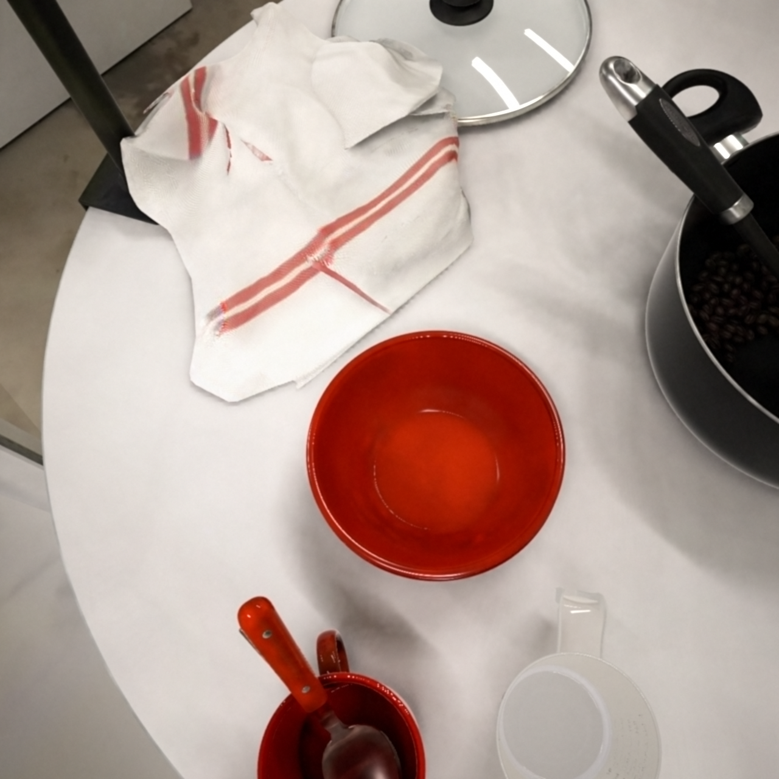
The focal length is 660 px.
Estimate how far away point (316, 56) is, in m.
0.579
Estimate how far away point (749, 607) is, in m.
0.429
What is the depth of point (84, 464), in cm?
50.2
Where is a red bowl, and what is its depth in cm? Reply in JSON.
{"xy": [446, 428], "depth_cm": 47.7}
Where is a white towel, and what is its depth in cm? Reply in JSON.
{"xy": [300, 128], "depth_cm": 55.5}
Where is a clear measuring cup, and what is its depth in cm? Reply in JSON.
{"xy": [611, 733], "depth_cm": 39.9}
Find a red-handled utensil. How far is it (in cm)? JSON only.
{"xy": [367, 742], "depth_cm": 39.0}
